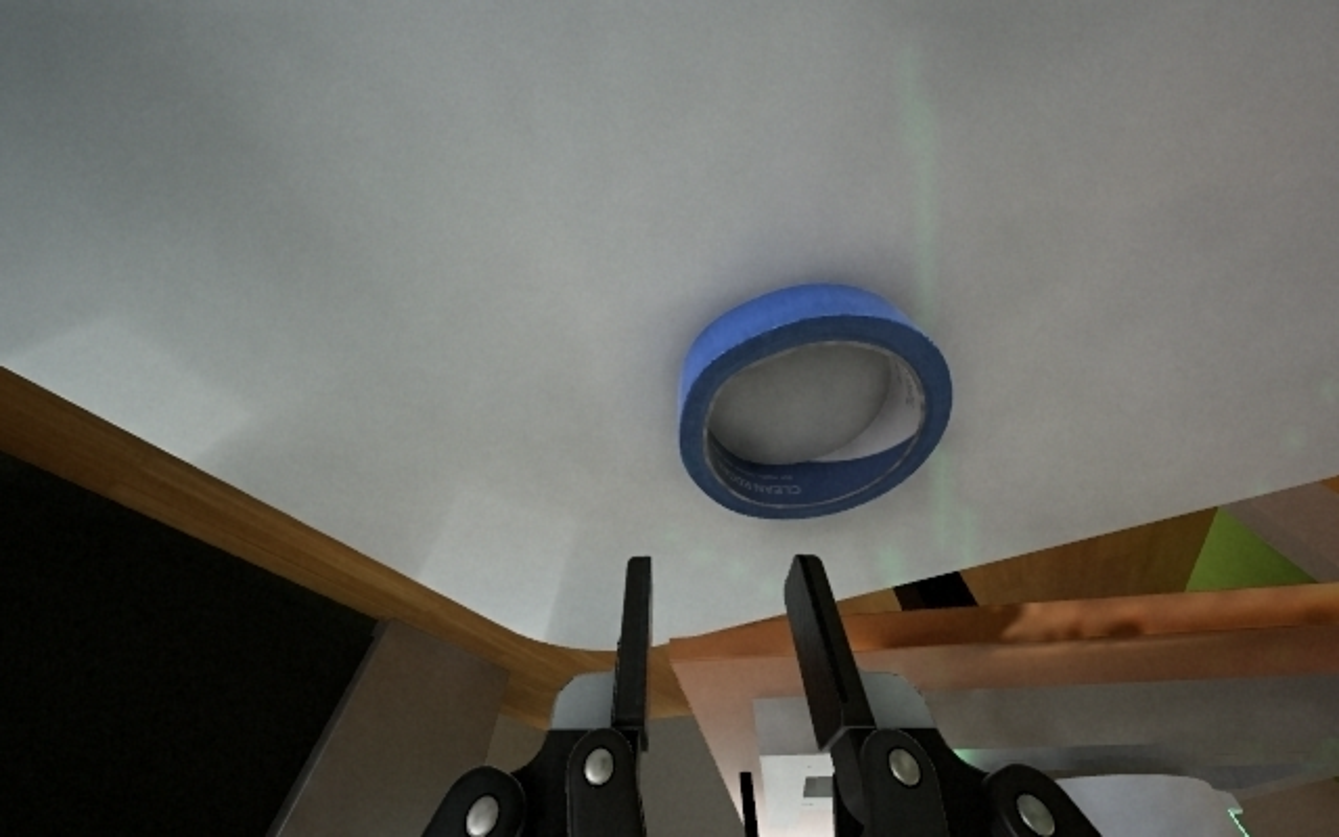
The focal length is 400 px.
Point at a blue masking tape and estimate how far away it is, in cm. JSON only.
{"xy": [871, 473], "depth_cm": 16.2}
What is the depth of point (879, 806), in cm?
6.7
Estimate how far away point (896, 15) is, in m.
0.095
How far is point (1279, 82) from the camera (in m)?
0.102
